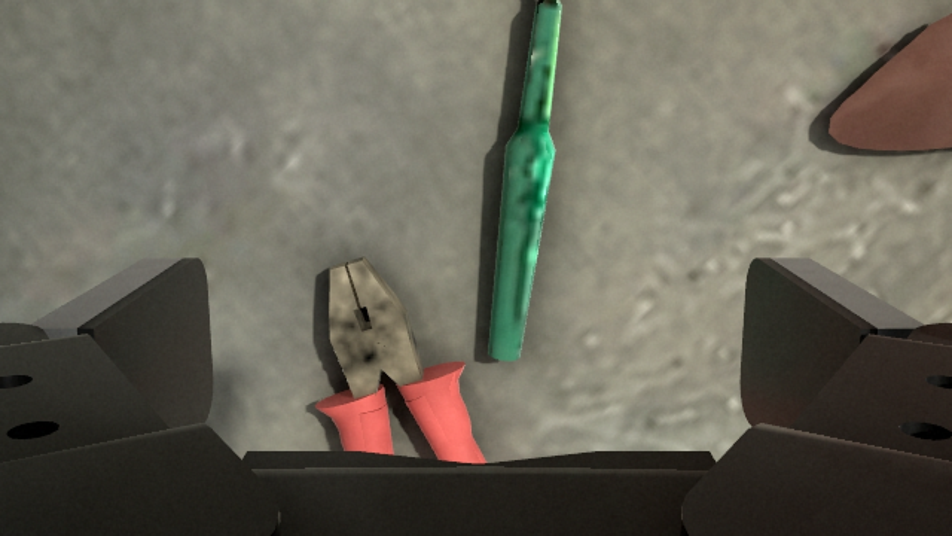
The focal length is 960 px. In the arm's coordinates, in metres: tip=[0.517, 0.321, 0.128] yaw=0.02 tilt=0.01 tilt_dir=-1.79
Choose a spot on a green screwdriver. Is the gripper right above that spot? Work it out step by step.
Green screwdriver: at (515, 207)
Where the gripper would land: (477, 165)
Gap right in the image ≈ 0.012 m
Gap up in the image ≈ -0.012 m
Image right, in the arm's axes = (cos(yaw), sin(yaw)) = (cos(0.02), sin(0.02)) = (1.000, 0.020)
Image up, in the arm's axes = (-sin(yaw), cos(yaw)) = (-0.020, 1.000)
Move = gap right × image right + gap up × image up = 0.012 × (1.000, 0.020) + (-0.012) × (-0.020, 1.000) = (0.012, -0.012) m
Target = tip + move = (0.517, 0.321) + (0.012, -0.012) = (0.529, 0.309) m
Length of the move = √(0.012² + (-0.012)²) = 0.017 m
Lined up (within 0.02 m)? 0.017 < 0.02, so yes
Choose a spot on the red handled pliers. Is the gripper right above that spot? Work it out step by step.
Red handled pliers: at (360, 428)
Where the gripper would land: (477, 165)
Gap right in the image ≈ -0.040 m
Gap up in the image ≈ -0.087 m
Image right, in the arm's axes = (cos(yaw), sin(yaw)) = (cos(0.02), sin(0.02)) = (1.000, 0.020)
Image up, in the arm's axes = (-sin(yaw), cos(yaw)) = (-0.020, 1.000)
Move = gap right × image right + gap up × image up = -0.040 × (1.000, 0.020) + (-0.087) × (-0.020, 1.000) = (-0.038, -0.088) m
Target = tip + move = (0.517, 0.321) + (-0.038, -0.088) = (0.479, 0.233) m
Length of the move = √((-0.038)² + (-0.088)²) = 0.096 m
Lined up (within 0.02 m)? 0.096 ≥ 0.02, so no
